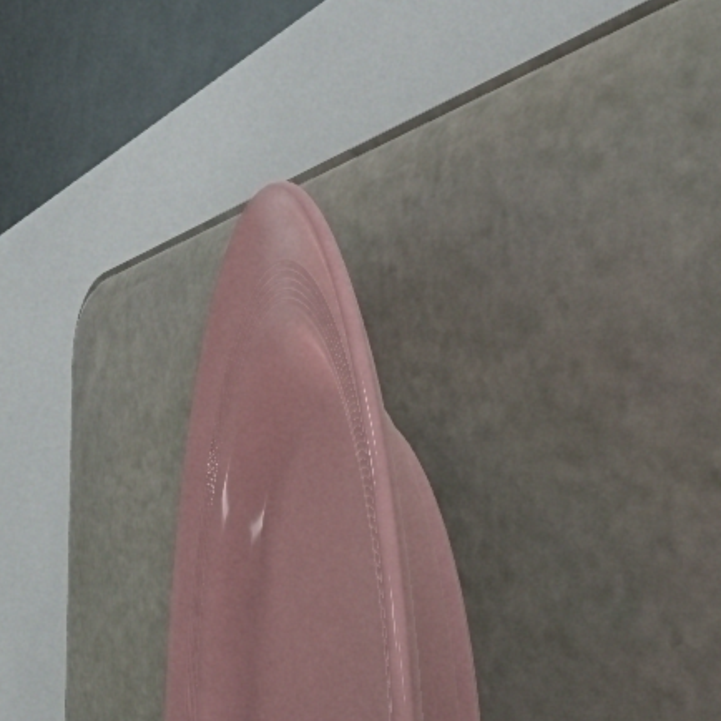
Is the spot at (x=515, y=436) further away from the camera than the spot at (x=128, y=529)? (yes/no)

No.

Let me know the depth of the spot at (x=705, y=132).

0.136 meters.

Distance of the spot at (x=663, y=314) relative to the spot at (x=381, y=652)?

0.072 meters.

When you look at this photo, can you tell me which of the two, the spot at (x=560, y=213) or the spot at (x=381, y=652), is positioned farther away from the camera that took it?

The spot at (x=560, y=213).

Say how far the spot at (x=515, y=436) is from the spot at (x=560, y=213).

0.043 meters.

